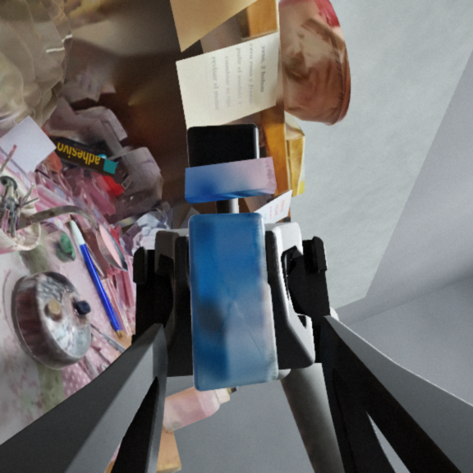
Input: How far ahead of the fingertips is the point at (x=240, y=216), measured along the gripper's pointing direction?
Output: 1.6 cm.
Input: Which way and how far, on each of its three axes, should the hand travel to reach the point at (x=20, y=22)?
Output: 17.1 cm to the left, 8.6 cm up, 27.9 cm forward.
Input: If I want the fingers aimed exactly at the point at (x=240, y=216), how do I shift them without going forward?
Output: 0.1 cm to the left, 3.2 cm up.
Input: Robot self-check: advance 20 cm in gripper direction; still short of the metal alcohol burner at (x=58, y=313)? Reply YES or NO.
Output: NO.
Input: What side-to-side motion aligns the claw with the metal alcohol burner at (x=58, y=313)?
Output: 14.5 cm to the left.
